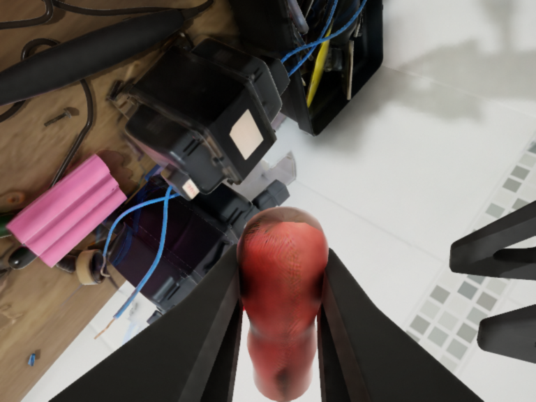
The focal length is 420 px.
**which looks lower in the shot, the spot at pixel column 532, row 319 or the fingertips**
the spot at pixel column 532, row 319

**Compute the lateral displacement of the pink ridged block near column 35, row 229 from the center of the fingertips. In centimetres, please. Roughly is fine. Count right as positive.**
-23

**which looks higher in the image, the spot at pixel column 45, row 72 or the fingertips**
the spot at pixel column 45, row 72

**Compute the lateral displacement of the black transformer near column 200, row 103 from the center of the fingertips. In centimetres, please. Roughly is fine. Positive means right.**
-8

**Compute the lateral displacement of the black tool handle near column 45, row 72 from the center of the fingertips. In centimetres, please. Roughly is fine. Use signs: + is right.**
-19

